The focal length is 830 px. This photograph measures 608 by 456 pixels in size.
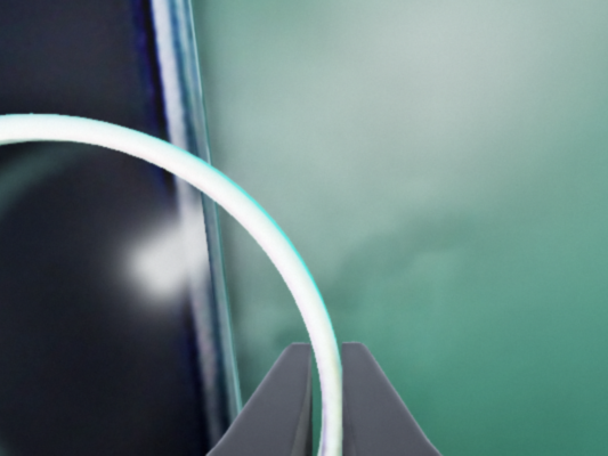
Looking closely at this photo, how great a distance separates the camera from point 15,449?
14.1cm

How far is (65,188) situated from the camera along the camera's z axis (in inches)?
5.43

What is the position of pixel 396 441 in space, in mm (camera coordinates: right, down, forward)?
(9, 21, 80)

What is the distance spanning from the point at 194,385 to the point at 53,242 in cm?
3.4

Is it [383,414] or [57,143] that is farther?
[57,143]

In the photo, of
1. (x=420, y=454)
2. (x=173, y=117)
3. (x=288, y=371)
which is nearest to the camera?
(x=420, y=454)

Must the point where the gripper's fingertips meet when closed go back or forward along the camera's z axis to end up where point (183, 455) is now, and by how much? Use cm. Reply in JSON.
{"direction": "forward", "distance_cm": 2.4}

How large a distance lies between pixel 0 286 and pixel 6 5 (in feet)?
0.15

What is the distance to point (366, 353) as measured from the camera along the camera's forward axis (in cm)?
10.6

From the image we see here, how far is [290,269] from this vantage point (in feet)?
0.36

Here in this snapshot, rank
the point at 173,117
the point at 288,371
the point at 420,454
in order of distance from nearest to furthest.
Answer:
the point at 420,454, the point at 288,371, the point at 173,117

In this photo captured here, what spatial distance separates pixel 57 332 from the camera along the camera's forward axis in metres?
0.14

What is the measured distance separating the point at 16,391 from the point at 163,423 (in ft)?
0.08

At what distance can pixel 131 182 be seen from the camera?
5.41 inches

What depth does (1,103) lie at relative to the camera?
0.14 metres

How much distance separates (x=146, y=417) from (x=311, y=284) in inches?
1.87

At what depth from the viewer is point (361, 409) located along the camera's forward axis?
0.09 meters

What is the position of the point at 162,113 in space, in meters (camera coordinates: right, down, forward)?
(-0.023, -0.019, 0.136)

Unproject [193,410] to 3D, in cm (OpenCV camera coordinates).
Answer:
(-1.9, 3.1, 14.0)

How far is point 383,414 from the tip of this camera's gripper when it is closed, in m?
0.03

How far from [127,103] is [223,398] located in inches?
2.04

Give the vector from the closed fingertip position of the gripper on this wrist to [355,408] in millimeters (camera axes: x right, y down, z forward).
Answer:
(2, -2, -28)

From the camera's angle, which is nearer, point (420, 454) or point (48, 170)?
point (420, 454)

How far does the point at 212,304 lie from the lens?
0.14m

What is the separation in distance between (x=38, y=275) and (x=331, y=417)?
58 millimetres
